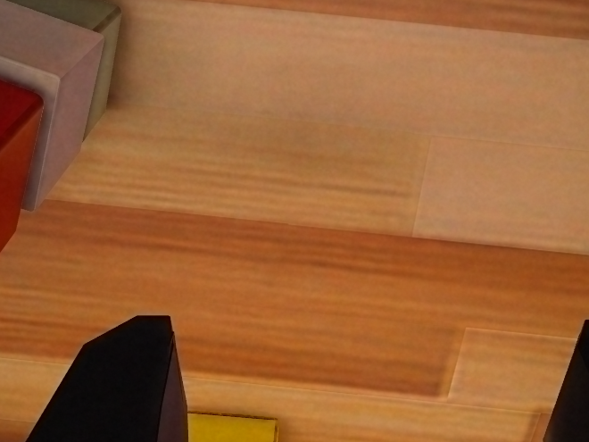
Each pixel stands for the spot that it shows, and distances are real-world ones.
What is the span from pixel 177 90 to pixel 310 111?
0.035 m

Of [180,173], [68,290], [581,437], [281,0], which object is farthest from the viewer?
[68,290]

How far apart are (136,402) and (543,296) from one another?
0.158 meters

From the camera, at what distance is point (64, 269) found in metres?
0.217

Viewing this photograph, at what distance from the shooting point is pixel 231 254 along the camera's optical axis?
0.211 m

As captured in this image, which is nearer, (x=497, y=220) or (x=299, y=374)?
(x=497, y=220)

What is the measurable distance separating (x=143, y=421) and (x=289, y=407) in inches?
6.47

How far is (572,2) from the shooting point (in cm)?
17.1

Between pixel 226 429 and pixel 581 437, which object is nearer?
pixel 581 437

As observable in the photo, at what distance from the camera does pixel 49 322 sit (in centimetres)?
22.8

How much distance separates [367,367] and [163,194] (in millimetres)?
85

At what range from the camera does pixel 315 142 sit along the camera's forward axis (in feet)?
0.631

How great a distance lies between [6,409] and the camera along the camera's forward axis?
0.814 feet

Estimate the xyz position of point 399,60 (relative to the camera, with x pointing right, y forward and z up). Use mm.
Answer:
(26, 180, 40)

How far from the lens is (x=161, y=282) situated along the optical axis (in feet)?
0.715

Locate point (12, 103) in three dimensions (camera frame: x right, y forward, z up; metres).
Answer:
(-0.047, 0.120, 0.020)

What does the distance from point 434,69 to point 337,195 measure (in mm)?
43

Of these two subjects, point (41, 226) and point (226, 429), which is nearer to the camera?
point (41, 226)

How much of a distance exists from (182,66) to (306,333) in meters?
0.091

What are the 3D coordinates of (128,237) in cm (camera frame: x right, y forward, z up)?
(-4.9, 21.0, -0.5)

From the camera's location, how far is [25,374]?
24.0 cm

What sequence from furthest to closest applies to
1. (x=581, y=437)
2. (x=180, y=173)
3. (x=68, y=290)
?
(x=68, y=290), (x=180, y=173), (x=581, y=437)

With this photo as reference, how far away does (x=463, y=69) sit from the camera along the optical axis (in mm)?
180
